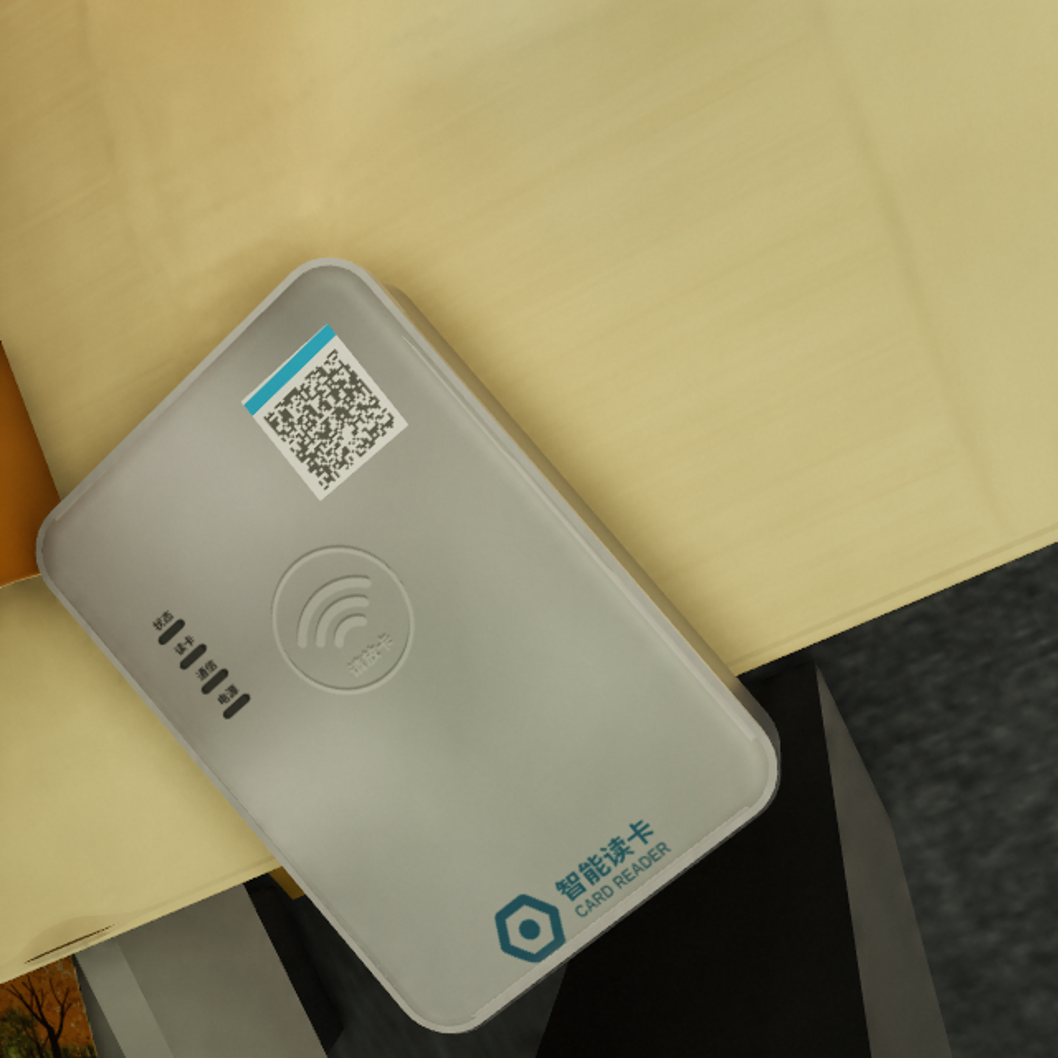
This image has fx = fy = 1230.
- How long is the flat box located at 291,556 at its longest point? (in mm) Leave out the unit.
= 124
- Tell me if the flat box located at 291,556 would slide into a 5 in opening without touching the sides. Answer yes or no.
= yes
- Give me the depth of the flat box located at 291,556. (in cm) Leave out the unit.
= 22.2
